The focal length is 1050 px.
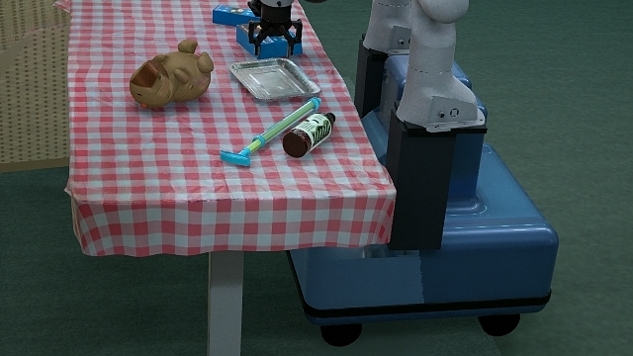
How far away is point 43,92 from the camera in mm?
3632

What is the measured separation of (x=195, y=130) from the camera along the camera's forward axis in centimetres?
252.7

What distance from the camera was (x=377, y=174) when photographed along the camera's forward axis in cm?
238.1

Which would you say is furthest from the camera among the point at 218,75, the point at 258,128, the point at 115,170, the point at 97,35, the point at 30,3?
the point at 30,3

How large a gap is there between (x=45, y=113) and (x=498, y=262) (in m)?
1.711

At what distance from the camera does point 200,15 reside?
325.5 centimetres

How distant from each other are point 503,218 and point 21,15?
1729mm

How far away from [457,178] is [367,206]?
0.718 metres

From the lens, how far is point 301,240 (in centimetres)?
232.4

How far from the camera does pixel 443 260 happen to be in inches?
112.58

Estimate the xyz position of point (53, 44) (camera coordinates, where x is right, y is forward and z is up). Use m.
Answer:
(-0.895, 3.569, 0.453)

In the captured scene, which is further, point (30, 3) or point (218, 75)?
point (30, 3)

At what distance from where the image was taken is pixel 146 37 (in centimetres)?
305.9

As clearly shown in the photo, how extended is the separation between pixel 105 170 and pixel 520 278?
124.8cm

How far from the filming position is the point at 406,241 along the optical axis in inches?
108.58

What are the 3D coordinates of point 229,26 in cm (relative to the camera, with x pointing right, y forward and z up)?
(-26.3, 318.5, 46.2)

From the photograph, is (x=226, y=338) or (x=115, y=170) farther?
(x=226, y=338)
